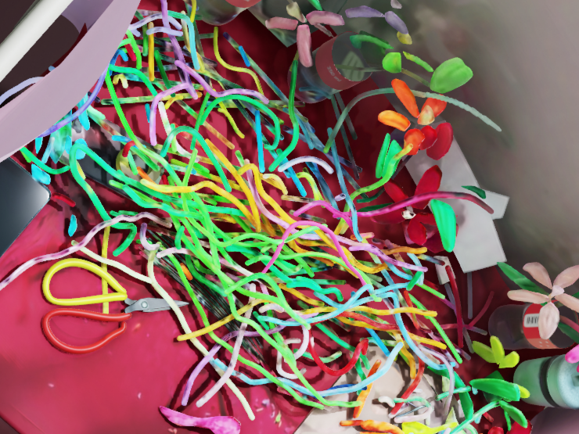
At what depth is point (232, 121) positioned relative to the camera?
1.021 metres

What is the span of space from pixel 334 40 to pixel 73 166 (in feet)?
1.049

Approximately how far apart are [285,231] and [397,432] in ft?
0.940

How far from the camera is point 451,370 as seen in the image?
1.140 m

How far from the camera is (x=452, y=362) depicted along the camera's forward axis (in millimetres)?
1154

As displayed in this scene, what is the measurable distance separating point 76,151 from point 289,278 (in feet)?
0.904

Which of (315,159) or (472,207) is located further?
(472,207)

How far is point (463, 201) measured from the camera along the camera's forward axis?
1.179 metres

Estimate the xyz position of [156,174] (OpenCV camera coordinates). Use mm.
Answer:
(-142, -45, 989)

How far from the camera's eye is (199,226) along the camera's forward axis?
38.17 inches

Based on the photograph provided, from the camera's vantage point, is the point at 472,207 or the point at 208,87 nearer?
the point at 208,87

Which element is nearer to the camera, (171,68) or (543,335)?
(171,68)

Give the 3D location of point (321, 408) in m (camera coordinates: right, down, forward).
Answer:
(0.036, 0.219, 1.063)

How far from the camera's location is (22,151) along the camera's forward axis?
3.033 feet

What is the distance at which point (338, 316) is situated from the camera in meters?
1.038

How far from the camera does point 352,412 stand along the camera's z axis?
1095 millimetres

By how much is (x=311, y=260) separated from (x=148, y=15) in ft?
1.075
